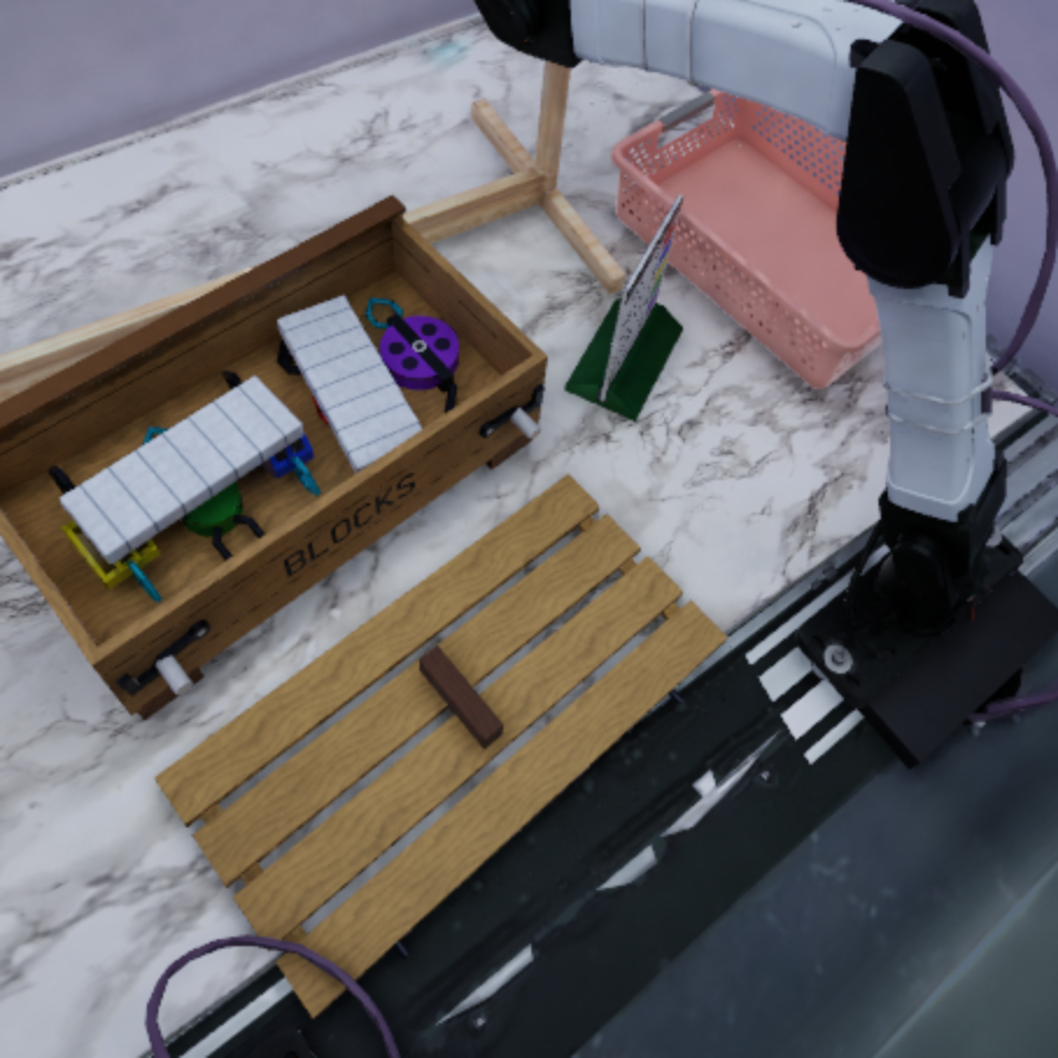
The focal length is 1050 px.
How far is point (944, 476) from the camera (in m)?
0.663
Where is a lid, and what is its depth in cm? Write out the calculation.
Pixel: (236, 854)
Endpoints: (235, 900), (671, 580)
Apparent size = sqrt((671 - 235)^2 + (900 - 580)^2) = 541 px
True size: about 35.7 cm
Distance = focal length * true size / apparent size = 1050 * 35.7 / 541 = 69.3 cm
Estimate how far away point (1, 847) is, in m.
0.656
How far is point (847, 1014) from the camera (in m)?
0.660
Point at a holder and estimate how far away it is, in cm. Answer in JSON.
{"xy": [632, 390], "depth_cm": 89.1}
